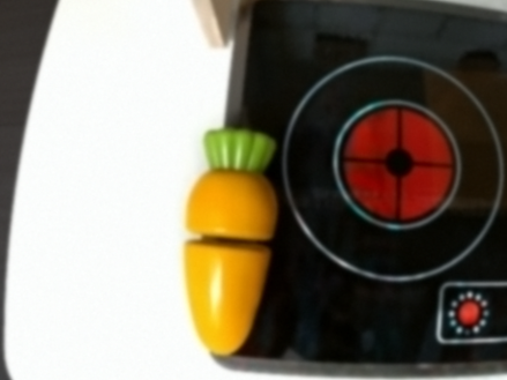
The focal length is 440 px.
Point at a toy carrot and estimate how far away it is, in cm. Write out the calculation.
Location: (246, 200)
Opposite edges: (209, 350), (244, 129)
Span in the image = √((244 − 209)² + (350 − 129)²) = 224 px
Actual span ≈ 8.8 cm
Depth = focal length × actual span / span in the image = 440 × 8.8 / 224 = 17.3 cm
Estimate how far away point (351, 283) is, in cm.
19.2
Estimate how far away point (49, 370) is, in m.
0.185
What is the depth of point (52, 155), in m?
0.207
